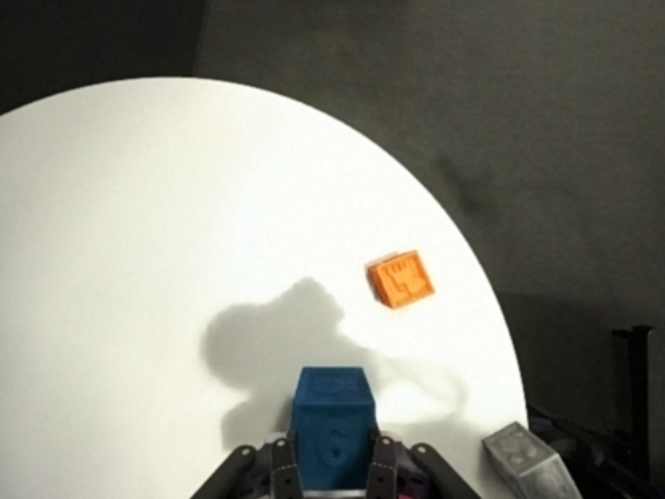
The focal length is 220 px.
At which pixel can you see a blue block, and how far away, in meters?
(349,412), 0.144 meters

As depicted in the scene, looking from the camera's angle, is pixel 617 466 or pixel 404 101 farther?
pixel 404 101

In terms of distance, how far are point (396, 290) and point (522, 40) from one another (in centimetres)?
182.1

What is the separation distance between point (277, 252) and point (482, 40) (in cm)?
172.2

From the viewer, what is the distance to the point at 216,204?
0.313 meters

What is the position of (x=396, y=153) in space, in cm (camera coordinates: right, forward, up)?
(32.7, 112.9, 49.4)

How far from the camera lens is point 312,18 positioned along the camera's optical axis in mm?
1218

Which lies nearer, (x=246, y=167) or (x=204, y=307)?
(x=204, y=307)

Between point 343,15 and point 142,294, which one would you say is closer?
point 142,294

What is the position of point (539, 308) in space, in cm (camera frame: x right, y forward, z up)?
(98.7, 104.5, -28.2)

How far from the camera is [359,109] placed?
1.156m

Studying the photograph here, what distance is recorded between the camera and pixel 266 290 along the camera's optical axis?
300 millimetres

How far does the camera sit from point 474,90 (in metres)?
1.180

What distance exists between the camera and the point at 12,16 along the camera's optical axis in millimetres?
527

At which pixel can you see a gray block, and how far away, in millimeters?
(534,459), 239 millimeters

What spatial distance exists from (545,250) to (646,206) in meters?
0.591

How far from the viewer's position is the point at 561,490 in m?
0.231

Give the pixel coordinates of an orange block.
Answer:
[402, 290]

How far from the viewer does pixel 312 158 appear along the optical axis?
323 millimetres

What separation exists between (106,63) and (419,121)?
128.6cm
